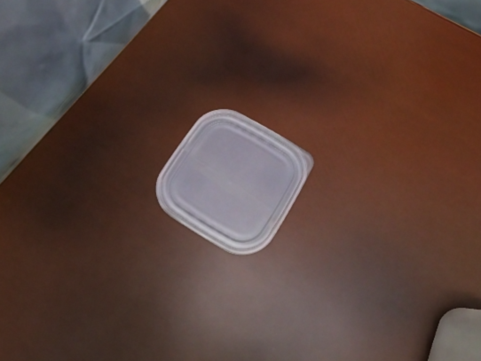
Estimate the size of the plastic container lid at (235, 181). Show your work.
Actual size ≈ 11.6 cm
Opposite edges: (177, 147), (287, 213)
Size in the image = √((287 − 177)² + (213 − 147)²) = 128 px
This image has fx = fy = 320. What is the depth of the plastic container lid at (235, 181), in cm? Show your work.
Distance = focal length × actual size ÷ size in the image = 320 × 11.6 ÷ 128 = 29.0 cm
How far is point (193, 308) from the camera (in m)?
0.263
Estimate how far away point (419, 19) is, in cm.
34.5
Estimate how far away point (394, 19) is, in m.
0.345
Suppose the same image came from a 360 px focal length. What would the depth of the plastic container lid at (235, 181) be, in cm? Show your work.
Distance = focal length × actual size ÷ size in the image = 360 × 11.6 ÷ 128 = 32.6 cm
